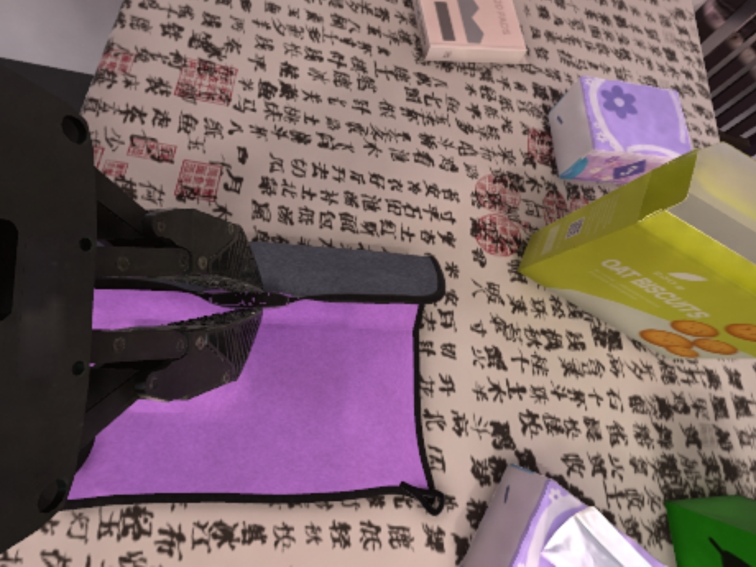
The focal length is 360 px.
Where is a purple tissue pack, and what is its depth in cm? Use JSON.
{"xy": [600, 148], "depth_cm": 36.9}
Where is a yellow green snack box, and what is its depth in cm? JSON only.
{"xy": [705, 216], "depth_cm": 27.2}
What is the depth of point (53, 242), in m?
0.07
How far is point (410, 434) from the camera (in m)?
0.31
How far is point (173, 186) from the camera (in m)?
0.34
